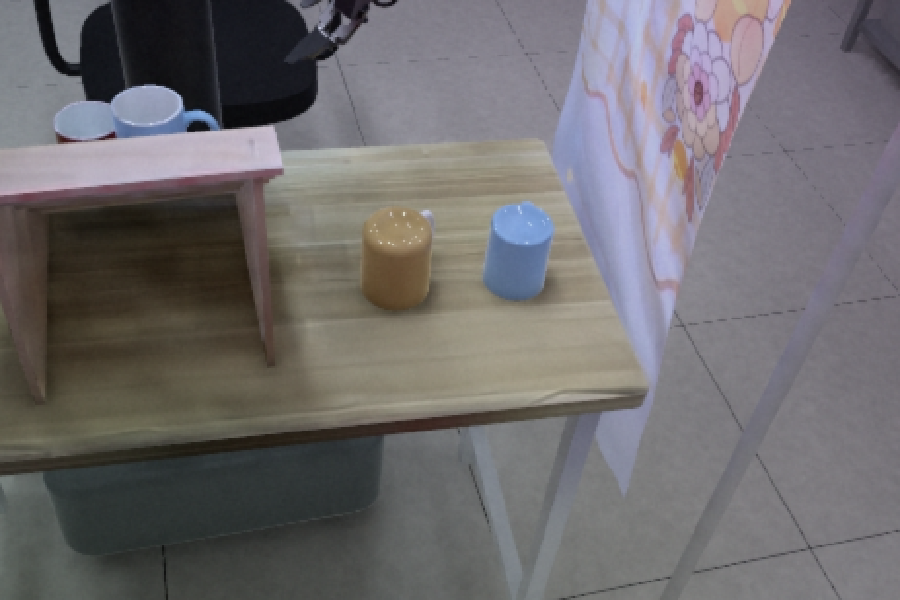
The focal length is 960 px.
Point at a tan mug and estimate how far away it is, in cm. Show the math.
Location: (400, 258)
Opposite edges: (389, 309), (401, 208)
Size in pixels = sqrt((401 - 389)**2 + (309 - 208)**2) = 102 px
Real size ~ 12.3 cm
Distance from the camera = focal length * real size / size in pixels = 960 * 12.3 / 102 = 115.8 cm
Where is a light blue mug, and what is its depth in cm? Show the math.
Location: (517, 236)
Opposite edges: (508, 299), (527, 200)
Size in pixels = sqrt((527 - 508)**2 + (299 - 200)**2) = 101 px
Real size ~ 12.8 cm
Distance from the camera = focal length * real size / size in pixels = 960 * 12.8 / 101 = 121.7 cm
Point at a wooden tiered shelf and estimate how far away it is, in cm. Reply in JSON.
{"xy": [129, 168], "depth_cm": 88.0}
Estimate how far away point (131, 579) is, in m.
1.705
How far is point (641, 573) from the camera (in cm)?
179.6
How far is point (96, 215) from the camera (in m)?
1.256
